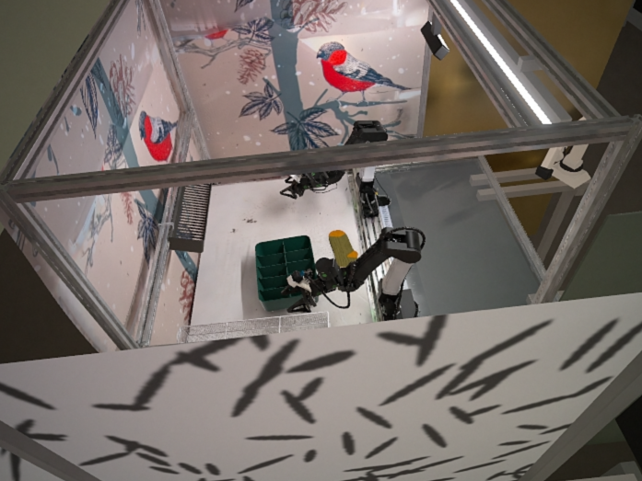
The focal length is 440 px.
Seen from the camera, the dark grey hanging basket near (x=175, y=245) lies at a depth of 5ft.
Looking through the camera, point (x=220, y=312) is about 6ft away.
Measured point to point, the dark grey hanging basket near (x=175, y=245) and point (x=111, y=262) are 1ft apart.
The vector from point (x=115, y=260) to point (x=215, y=143) has a length of 4ft.
Point (x=215, y=143) is at a depth of 7ft.
The camera's distance to point (x=322, y=139) comes out to 7ft.
The additional distance from the camera to point (x=340, y=36), beyond point (x=115, y=260), is 2ft.
The z-distance from the camera to point (x=111, y=262) is 4ft.
